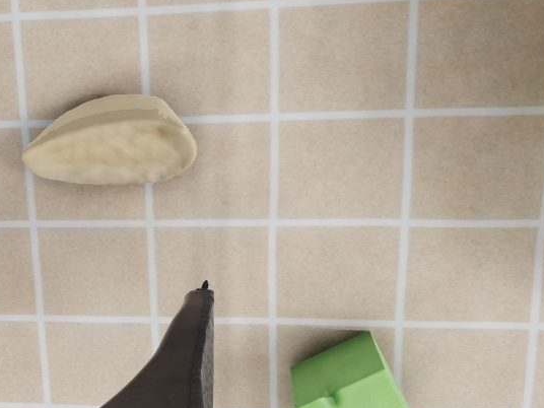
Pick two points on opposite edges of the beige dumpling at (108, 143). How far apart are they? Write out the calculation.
True size ≈ 3.2 cm
Edges: (107, 96), (110, 183)
Size in pixels = √((110 - 107)² + (183 - 96)²) = 87 px
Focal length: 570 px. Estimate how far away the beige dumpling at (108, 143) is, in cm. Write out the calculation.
Distance = focal length · true size / size in pixels = 570 · 3.2 / 87 = 21.0 cm
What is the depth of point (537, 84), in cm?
19.5
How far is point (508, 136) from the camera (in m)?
0.198
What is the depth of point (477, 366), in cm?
21.7
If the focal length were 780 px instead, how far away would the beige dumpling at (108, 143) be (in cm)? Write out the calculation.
Distance = focal length · true size / size in pixels = 780 · 3.2 / 87 = 28.7 cm
